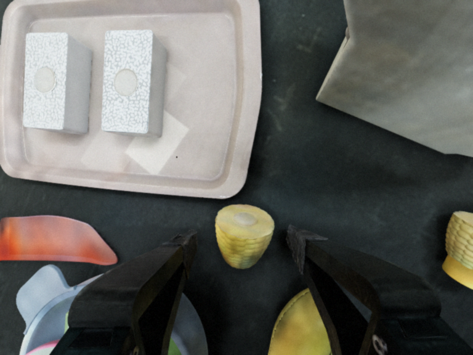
The maximum extent of the white block located at (54, 85) is roughly 7.2 centimetres.
In reality, the yellow toy food located at (241, 228) is 3.5 centimetres wide.
The segment joining the yellow toy food located at (241, 228) and the white block located at (54, 85) has a length of 17.1 centimetres.
